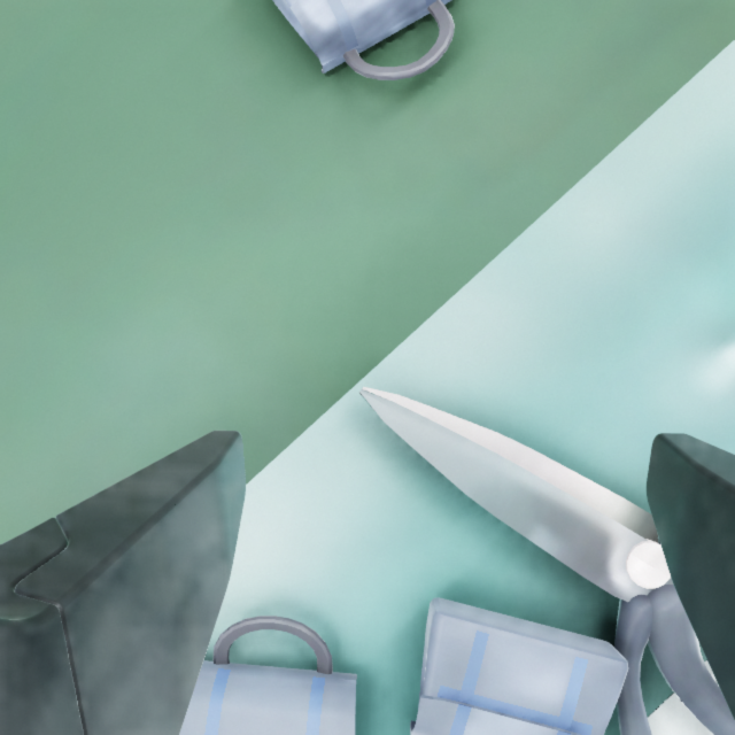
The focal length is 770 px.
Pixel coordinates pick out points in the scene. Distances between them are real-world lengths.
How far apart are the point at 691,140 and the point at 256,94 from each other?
114 mm

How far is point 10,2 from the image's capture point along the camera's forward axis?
20.7cm

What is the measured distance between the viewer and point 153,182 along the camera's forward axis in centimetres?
20.3

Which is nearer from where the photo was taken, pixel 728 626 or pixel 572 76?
pixel 728 626

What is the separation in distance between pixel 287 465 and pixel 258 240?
5.9cm

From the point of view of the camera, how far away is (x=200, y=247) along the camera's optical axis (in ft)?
0.661

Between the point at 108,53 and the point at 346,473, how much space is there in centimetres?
12.8

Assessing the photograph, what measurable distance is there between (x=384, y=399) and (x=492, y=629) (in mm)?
59

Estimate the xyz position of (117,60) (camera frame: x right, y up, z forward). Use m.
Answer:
(-0.066, 0.081, 0.205)

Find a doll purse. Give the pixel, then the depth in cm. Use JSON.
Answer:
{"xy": [340, 32], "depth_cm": 19.1}

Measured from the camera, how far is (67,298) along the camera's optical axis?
20.1cm

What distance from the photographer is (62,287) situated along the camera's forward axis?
0.661ft

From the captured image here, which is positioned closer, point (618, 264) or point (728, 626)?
point (728, 626)

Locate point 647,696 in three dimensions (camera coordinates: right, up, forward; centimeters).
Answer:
(6.9, -8.2, 19.2)

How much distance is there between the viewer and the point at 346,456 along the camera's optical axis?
0.646 feet

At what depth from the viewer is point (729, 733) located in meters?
0.182

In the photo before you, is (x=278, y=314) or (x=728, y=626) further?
(x=278, y=314)

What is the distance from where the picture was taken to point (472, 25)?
0.668 ft
